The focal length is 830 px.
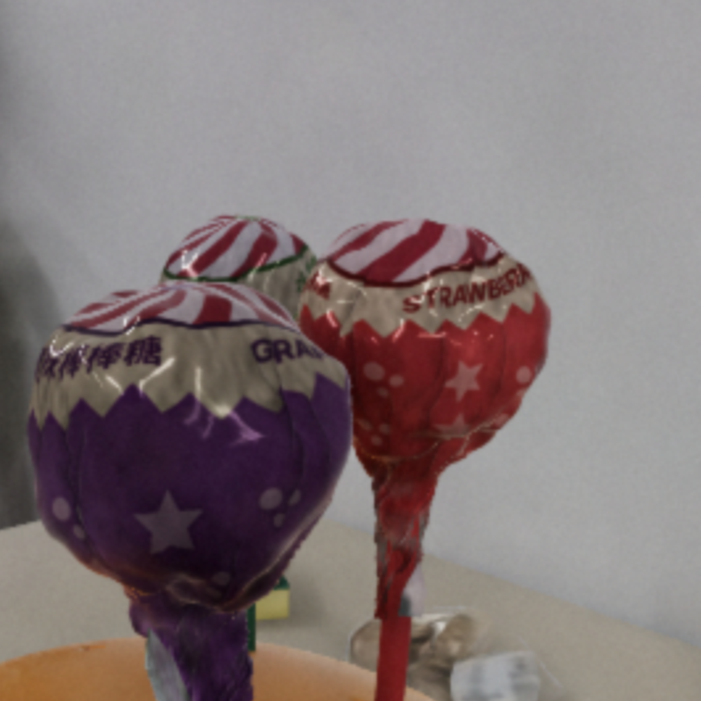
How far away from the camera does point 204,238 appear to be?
0.122 m

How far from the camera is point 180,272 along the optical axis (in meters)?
0.120

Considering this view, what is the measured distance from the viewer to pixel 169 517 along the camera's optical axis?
0.056 meters

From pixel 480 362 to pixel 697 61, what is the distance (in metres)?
0.577

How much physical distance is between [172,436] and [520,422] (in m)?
0.660

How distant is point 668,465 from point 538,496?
0.406 feet

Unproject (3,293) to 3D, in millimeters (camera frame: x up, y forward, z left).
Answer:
(111, 1318, 579)

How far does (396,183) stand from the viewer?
75.5 centimetres

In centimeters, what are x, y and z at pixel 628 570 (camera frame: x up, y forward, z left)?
(-17.0, 63.3, -23.0)

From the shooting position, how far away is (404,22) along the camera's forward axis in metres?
0.726

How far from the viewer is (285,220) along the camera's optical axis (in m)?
0.855

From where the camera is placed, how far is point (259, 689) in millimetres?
126

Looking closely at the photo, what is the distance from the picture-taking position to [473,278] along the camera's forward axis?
85mm
